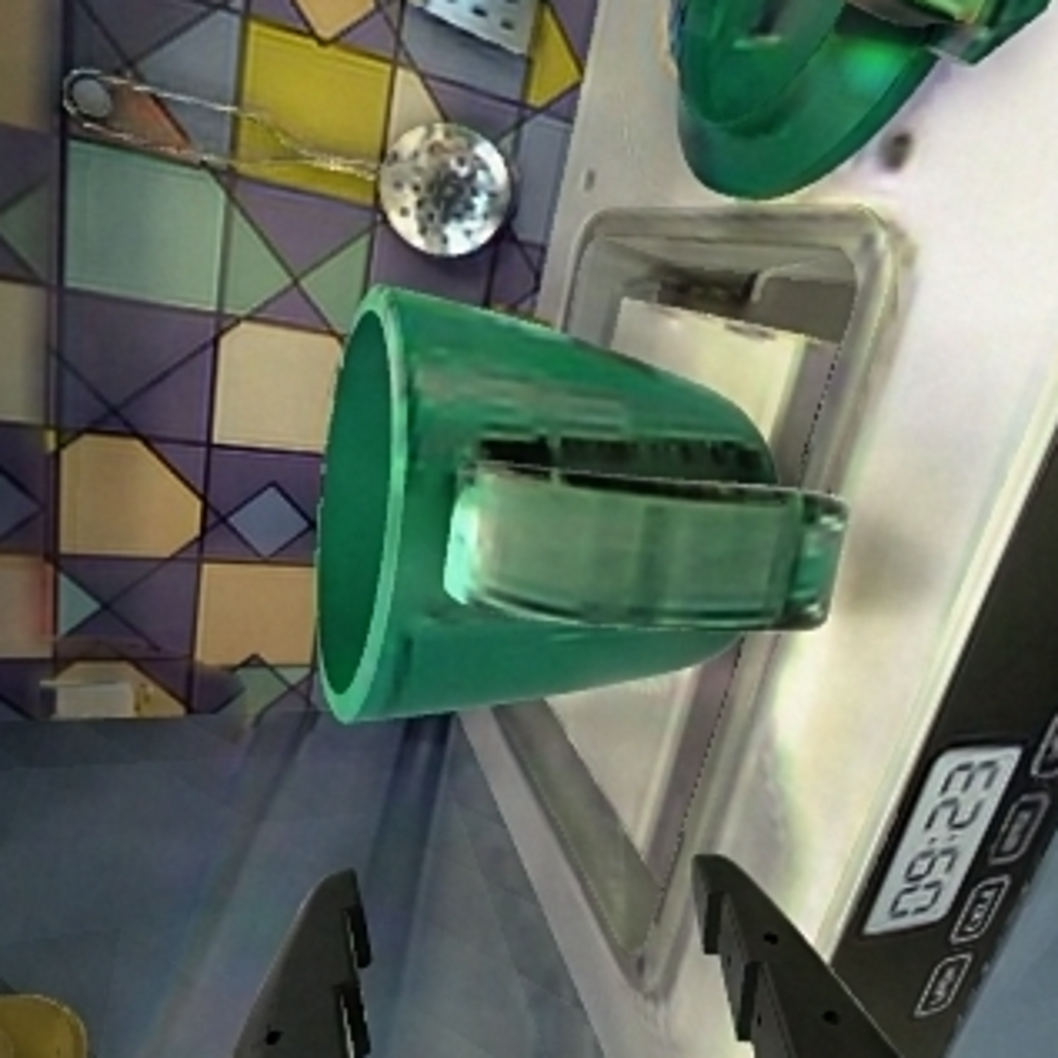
Operator: Edge to edge, how wide is the green container at <478, 572>? (Unit: centimetres) Answer in a sentence.
Robot: To fit around the green container at <478, 572>, the fingers should spread 8 centimeters.
Operator: Say the depth of the silver slotted spatula at <482, 5>. (Unit: centimetres) Answer in a sentence.
Robot: In camera coordinates, the silver slotted spatula at <482, 5> has a depth of 26 centimeters.
Operator: As seen in the photo, which lies farther from the camera: the silver skimmer at <465, 178> or the green container at <478, 572>? Answer in a sentence.
Robot: Depth comparison of the silver skimmer at <465, 178> and the green container at <478, 572>: the farther is the silver skimmer.
Operator: Tell me how far it is between the silver skimmer at <465, 178> and the green container at <478, 572>. (Unit: centimetres) Answer in a sentence.
Robot: distance from the silver skimmer at <465, 178> to the green container at <478, 572> is roughly 22 centimeters
